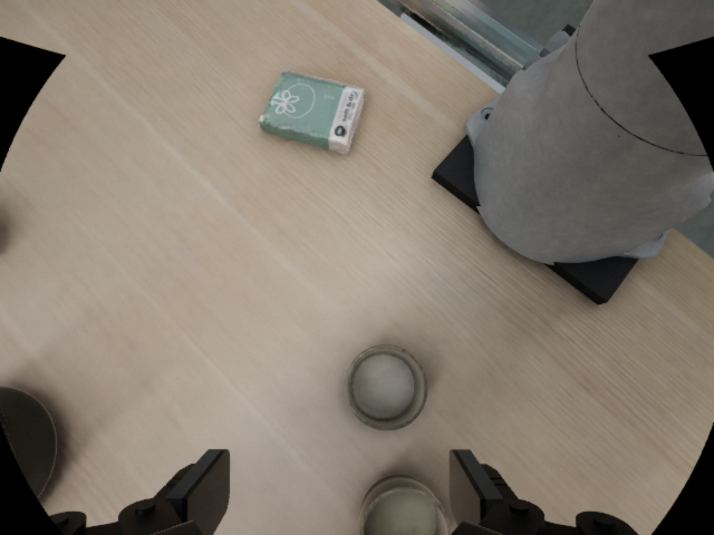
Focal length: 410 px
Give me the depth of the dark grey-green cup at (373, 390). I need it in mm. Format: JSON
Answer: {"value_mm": 308}
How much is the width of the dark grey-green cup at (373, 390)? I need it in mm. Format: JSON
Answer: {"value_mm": 56}
